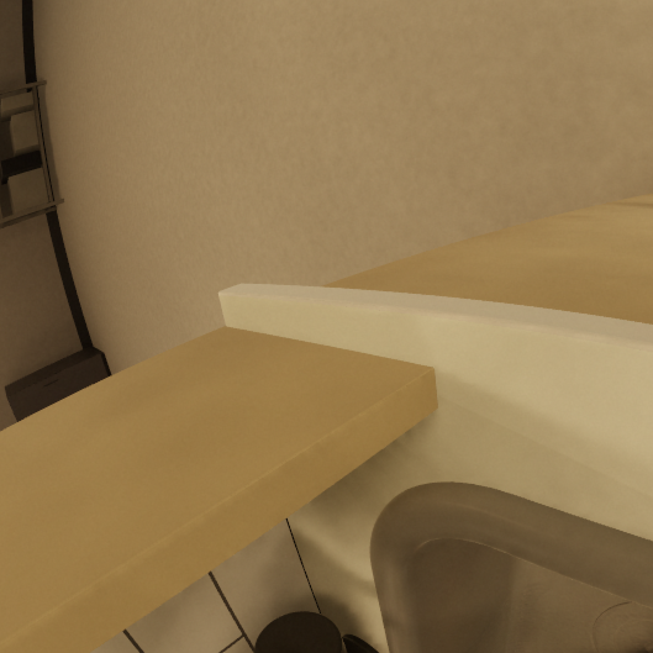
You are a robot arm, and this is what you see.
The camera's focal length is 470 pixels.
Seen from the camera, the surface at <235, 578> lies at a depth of 149 millimetres.
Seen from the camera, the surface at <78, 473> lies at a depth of 71 millimetres.
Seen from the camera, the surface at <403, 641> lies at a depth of 124 millimetres.
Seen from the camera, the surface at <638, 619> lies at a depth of 127 millimetres.
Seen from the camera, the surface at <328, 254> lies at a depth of 1138 millimetres.
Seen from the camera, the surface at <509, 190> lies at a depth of 737 millimetres.
